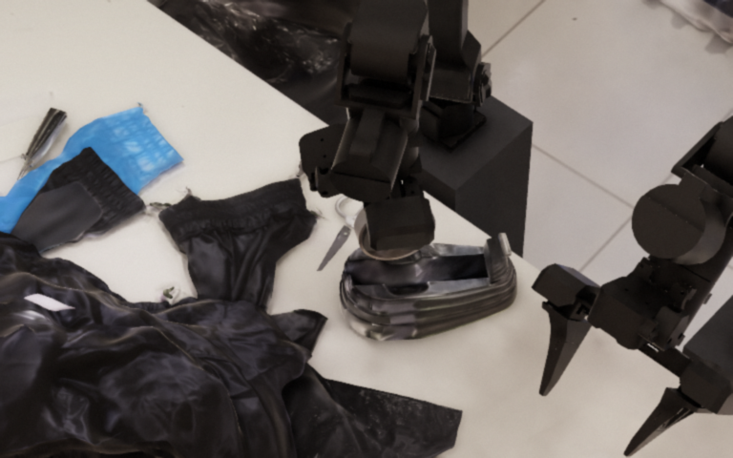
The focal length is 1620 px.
Prompt: How much distance separates the camera from the spot at pixel x=636, y=214? Measure in m. Round it.
Response: It's about 1.2 m away.

Prompt: What's the z-distance of the white handled scissors at x=335, y=244 from the camera? Measure in m. Round it.
Response: It's about 1.8 m away.

Prompt: How far is the black thread snips at x=47, y=134 to the black tape dispenser at x=429, y=279? Measure in m. Round it.
Response: Just about 0.5 m.

Prompt: The black thread snips at x=47, y=134 — depth? Measure in m. Round it.
Response: 1.9 m from the camera.

Prompt: How far back from the lens is the blue garment at x=136, y=144? Measure in m. Round it.
Response: About 1.9 m.

Prompt: Report the depth value at the black tape dispenser at x=429, y=279. Measure in m. Round it.
Response: I'd estimate 1.8 m.

Prompt: From the camera, how far is the spot at pixel x=312, y=431? Measure in m. Round it.
Response: The camera is 1.6 m from the spot at pixel x=312, y=431.

Prompt: At what distance from the camera does the spot at pixel x=21, y=281 appear? Measure in m. Round it.
Response: Around 1.7 m.

